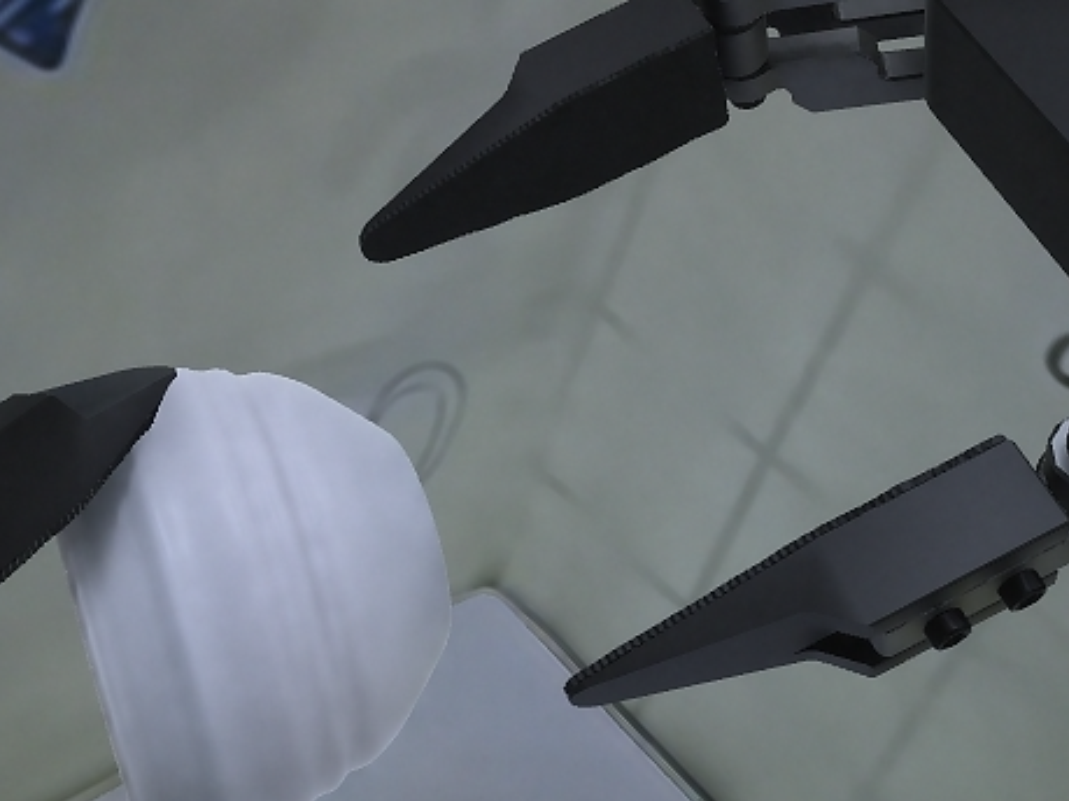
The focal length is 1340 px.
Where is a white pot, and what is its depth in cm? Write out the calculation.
Location: (299, 627)
Opposite edges: (202, 370), (316, 798)
Apparent size = √((316 − 202)² + (798 − 370)²) = 443 px
Actual size ≈ 5.5 cm
Distance from the camera = focal length × actual size ÷ apparent size = 1340 × 5.5 ÷ 443 = 16.6 cm
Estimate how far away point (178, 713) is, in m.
0.153
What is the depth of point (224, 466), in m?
0.156
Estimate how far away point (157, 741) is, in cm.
15.4
